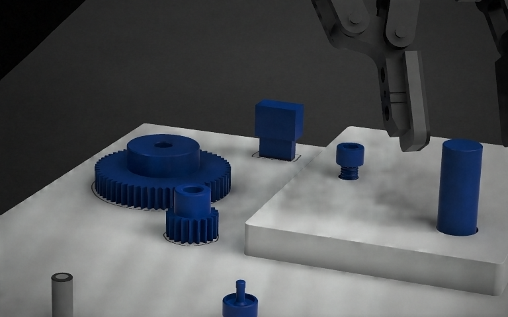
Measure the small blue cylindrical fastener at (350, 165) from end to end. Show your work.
Physical span: about 1.7 cm
Edges: (350, 142), (350, 180)
Span in the image = 180 - 142 = 38 px
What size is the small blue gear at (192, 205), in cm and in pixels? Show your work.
Physical span: about 2.6 cm
Edges: (192, 183), (192, 243)
Span in the image = 243 - 183 = 60 px
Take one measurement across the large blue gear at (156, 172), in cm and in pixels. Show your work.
Physical span: about 6.2 cm
Edges: (94, 172), (230, 172)
Span in the image = 230 - 94 = 136 px
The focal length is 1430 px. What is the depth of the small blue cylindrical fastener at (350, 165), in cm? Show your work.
Depth = focal length * physical span / span in the image = 1430 * 1.7 / 38 = 64.0 cm
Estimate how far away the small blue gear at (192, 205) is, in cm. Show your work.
Depth = focal length * physical span / span in the image = 1430 * 2.6 / 60 = 62.0 cm
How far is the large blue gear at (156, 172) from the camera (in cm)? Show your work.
Depth = focal length * physical span / span in the image = 1430 * 6.2 / 136 = 65.2 cm
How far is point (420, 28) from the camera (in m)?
1.017
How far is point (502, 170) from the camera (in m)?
0.654
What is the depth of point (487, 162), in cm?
66.5
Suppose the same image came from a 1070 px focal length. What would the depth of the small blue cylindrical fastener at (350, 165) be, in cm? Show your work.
Depth = focal length * physical span / span in the image = 1070 * 1.7 / 38 = 47.9 cm
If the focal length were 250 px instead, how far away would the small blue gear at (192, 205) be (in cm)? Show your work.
Depth = focal length * physical span / span in the image = 250 * 2.6 / 60 = 10.8 cm
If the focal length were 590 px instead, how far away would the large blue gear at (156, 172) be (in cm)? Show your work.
Depth = focal length * physical span / span in the image = 590 * 6.2 / 136 = 26.9 cm
